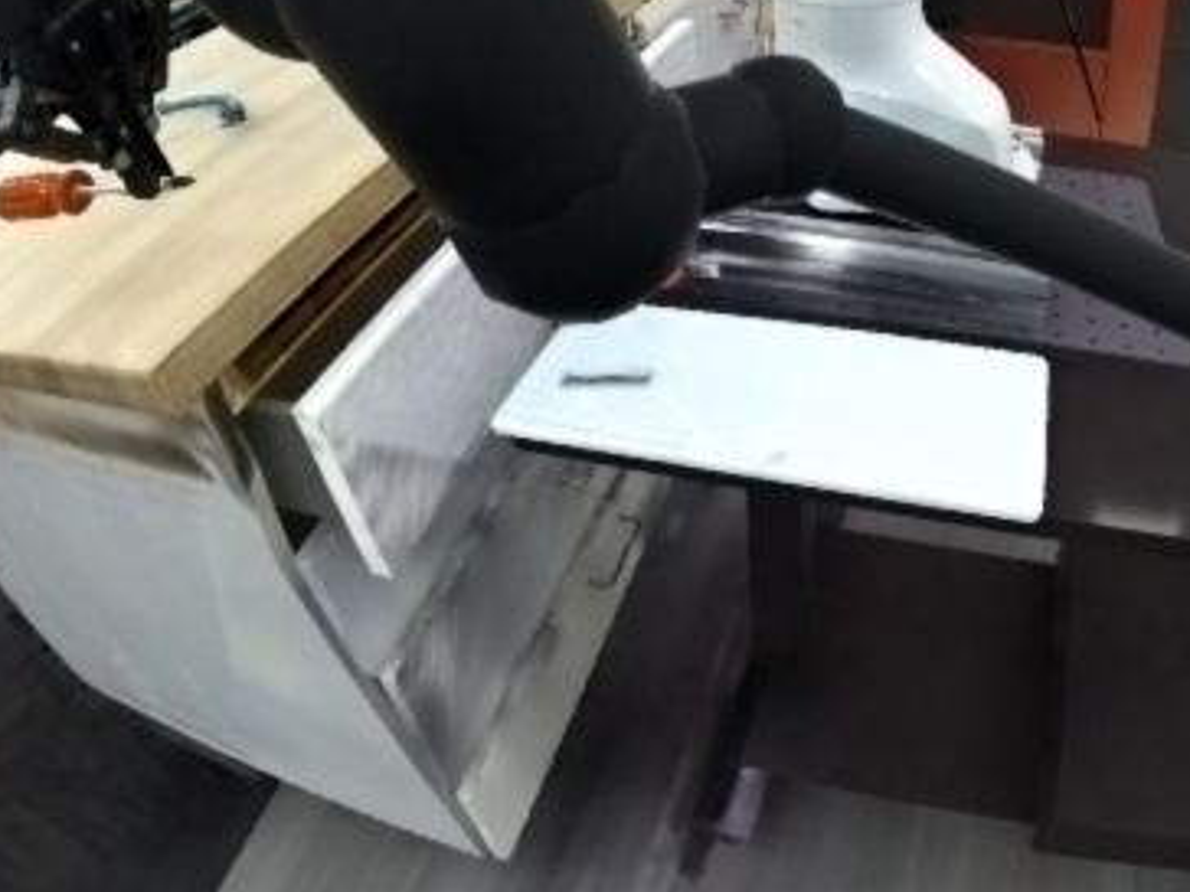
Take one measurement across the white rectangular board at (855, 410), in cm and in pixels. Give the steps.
True size ≈ 33.6 cm
Opposite edges: (536, 358), (1045, 441)
Size in pixels = √((1045 − 536)² + (441 − 358)²) = 516 px
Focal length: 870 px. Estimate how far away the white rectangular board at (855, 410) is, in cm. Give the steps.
Distance from the camera = focal length × true size ÷ size in pixels = 870 × 33.6 ÷ 516 = 56.7 cm
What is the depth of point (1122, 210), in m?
0.667
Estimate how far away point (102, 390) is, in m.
0.452
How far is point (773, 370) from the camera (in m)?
0.554
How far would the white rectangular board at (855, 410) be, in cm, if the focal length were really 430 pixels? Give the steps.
Distance from the camera = focal length × true size ÷ size in pixels = 430 × 33.6 ÷ 516 = 28.0 cm
